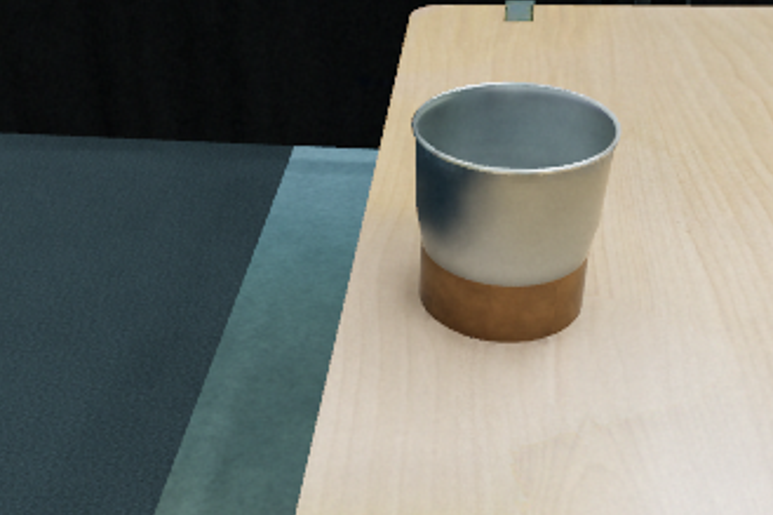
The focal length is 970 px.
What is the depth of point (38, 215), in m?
1.69
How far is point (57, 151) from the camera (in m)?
1.89
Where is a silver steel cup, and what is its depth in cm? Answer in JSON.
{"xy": [506, 243], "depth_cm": 36.6}
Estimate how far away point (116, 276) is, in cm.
151.2
